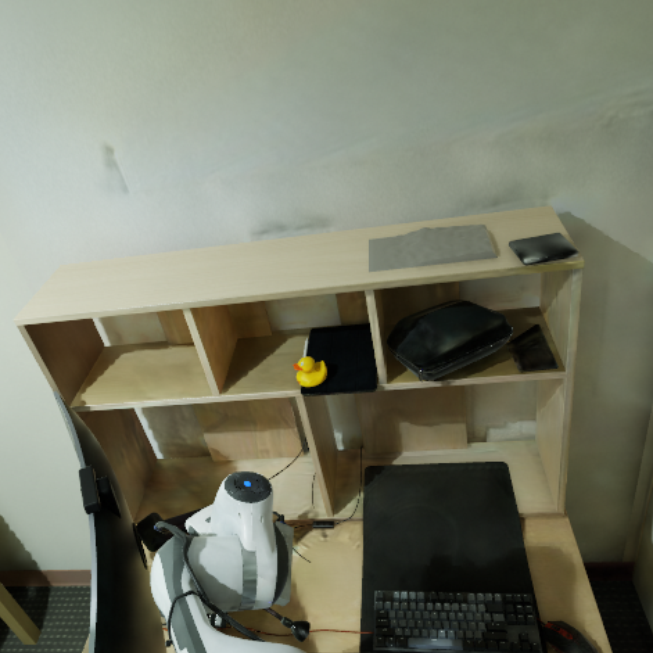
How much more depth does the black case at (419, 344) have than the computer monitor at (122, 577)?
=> About 0.23 metres
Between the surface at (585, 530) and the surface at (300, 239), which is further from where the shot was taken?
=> The surface at (585, 530)
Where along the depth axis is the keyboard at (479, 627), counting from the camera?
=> About 1.34 metres
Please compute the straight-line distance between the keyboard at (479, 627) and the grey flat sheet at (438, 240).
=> About 0.85 metres
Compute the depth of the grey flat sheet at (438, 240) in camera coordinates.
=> About 1.26 metres
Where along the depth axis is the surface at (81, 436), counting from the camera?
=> About 1.29 metres
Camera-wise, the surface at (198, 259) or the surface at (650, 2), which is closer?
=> The surface at (650, 2)
